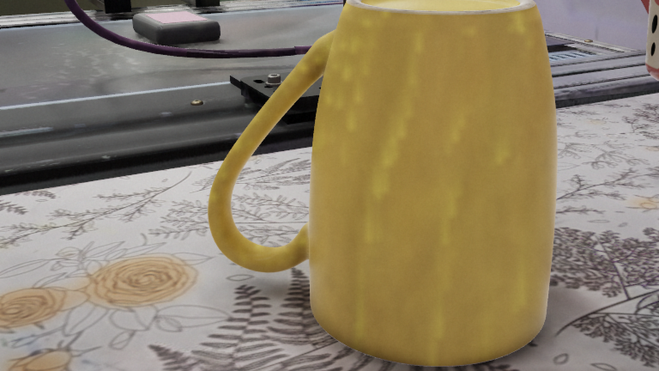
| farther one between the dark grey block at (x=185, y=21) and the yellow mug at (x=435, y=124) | The dark grey block. |
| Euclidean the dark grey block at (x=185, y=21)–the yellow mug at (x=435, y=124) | 0.549 m. |
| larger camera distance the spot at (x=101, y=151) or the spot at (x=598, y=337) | The spot at (x=101, y=151). |
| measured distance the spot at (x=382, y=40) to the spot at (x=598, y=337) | 0.119 m. |
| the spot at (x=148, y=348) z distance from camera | 0.230 m. |
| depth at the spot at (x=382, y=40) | 0.200 m. |
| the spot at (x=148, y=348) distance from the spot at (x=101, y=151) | 0.209 m. |
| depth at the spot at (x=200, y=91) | 0.526 m. |
